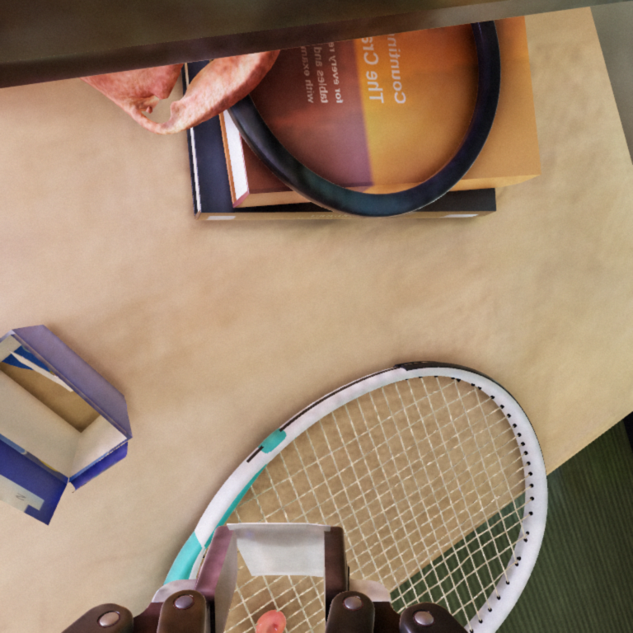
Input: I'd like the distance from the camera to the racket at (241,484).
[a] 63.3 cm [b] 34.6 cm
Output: b
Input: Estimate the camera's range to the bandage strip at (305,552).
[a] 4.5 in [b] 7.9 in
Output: b
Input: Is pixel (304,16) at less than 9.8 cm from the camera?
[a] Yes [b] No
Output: b
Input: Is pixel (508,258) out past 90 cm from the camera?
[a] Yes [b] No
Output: b
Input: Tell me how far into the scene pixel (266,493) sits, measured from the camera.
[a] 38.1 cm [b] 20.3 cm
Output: a
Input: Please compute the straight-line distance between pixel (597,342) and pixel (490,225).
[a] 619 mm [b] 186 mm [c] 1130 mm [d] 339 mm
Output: b
